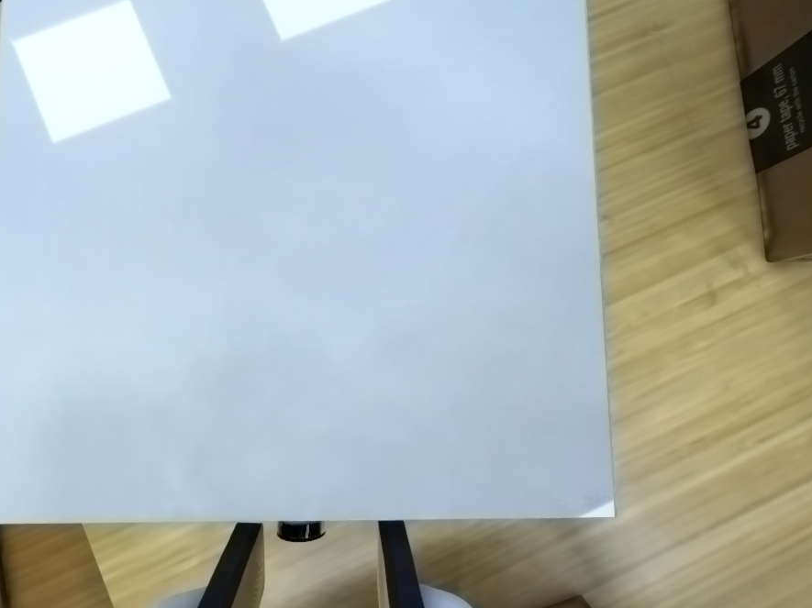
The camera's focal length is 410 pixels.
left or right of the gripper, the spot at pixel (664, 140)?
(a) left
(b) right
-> b
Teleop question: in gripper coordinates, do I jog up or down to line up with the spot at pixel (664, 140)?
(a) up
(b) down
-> a
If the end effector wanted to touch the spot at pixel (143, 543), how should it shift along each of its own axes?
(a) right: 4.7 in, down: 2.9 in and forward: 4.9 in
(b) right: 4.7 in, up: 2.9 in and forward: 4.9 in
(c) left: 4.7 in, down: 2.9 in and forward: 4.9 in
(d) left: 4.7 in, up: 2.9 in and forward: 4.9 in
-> c
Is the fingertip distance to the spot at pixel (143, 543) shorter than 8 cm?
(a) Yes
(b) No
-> b
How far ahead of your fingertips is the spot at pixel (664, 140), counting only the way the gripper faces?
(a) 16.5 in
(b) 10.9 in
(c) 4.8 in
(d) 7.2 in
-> d
